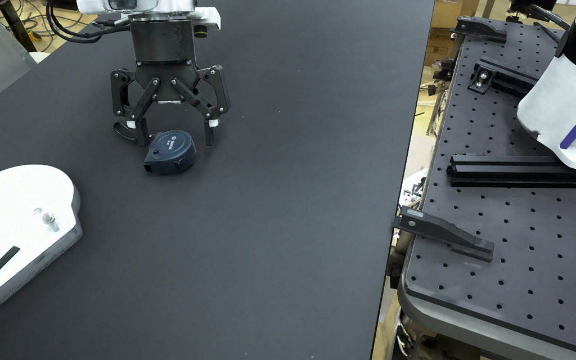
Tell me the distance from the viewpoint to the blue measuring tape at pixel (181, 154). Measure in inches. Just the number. 22.3
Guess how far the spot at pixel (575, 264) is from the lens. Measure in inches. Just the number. 18.8
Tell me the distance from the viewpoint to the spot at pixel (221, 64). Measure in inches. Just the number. 30.4
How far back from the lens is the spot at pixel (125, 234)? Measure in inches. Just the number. 20.4
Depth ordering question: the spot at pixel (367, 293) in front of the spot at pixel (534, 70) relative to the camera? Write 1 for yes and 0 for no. 1
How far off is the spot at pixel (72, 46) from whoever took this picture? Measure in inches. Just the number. 32.5
